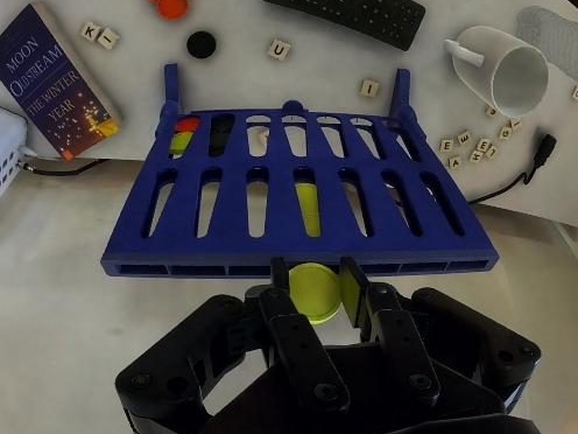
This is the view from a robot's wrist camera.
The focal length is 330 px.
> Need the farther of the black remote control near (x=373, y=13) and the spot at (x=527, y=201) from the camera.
spot at (x=527, y=201)
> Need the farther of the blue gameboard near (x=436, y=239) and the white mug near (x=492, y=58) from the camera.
white mug
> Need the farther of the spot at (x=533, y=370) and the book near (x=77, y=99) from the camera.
book near (x=77, y=99)
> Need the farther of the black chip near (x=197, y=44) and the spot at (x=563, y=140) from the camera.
spot at (x=563, y=140)
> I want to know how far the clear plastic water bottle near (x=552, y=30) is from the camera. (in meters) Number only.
0.232
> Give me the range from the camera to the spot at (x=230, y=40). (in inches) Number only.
12.3
